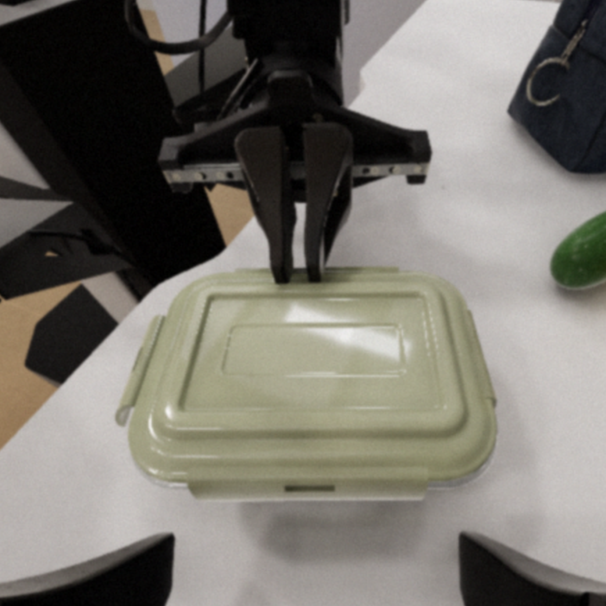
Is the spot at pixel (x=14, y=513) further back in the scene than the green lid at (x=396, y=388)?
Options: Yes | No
Yes
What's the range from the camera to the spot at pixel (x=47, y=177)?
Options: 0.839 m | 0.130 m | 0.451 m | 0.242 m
0.451 m
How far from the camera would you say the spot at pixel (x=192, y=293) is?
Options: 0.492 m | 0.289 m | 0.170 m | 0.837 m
0.170 m
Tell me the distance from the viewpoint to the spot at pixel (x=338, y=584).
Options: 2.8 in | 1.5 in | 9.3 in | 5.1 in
5.1 in
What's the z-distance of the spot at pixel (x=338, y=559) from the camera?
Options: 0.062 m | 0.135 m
0.135 m
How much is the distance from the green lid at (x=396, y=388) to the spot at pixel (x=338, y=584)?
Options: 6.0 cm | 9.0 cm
9.0 cm
